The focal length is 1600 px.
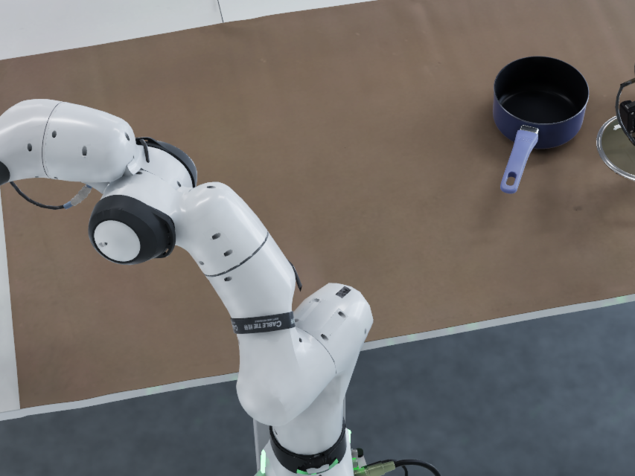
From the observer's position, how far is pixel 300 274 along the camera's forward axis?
2.731m

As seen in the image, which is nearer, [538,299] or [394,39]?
[538,299]

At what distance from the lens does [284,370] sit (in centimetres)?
227.7

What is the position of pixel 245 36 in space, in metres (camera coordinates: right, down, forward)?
(-0.139, -0.389, 3.088)

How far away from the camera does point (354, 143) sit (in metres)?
2.919

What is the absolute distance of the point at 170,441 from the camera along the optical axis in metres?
3.401

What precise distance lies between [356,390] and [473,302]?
2.745ft

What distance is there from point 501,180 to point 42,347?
85.9cm

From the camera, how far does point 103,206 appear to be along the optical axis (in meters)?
2.206

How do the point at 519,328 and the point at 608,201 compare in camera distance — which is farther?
the point at 519,328

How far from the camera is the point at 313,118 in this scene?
295.8 cm

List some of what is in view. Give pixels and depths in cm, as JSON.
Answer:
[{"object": "blue pot", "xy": [541, 117], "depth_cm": 294.8}]

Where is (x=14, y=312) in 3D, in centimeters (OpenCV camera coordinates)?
(-50.7, 12.4, 268.9)

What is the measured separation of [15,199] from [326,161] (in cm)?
55.8

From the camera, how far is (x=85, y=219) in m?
2.814

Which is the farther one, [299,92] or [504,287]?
[299,92]

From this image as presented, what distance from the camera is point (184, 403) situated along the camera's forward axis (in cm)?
346.0

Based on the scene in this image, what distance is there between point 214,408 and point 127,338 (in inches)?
32.65
